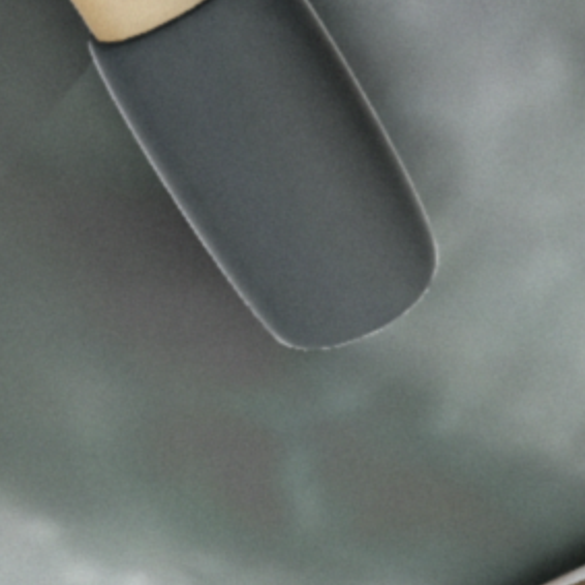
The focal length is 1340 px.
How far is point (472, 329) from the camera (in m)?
0.255
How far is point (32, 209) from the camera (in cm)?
23.4
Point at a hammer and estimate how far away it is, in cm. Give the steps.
Pixel: (247, 180)
Opposite edges: (169, 194), (357, 84)
Span in pixels = √((357 - 169)² + (194 - 84)²) = 218 px
Real span ≈ 3.3 cm
Depth = focal length · real span / span in pixels = 1340 · 3.3 / 218 = 20.3 cm
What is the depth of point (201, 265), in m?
0.243
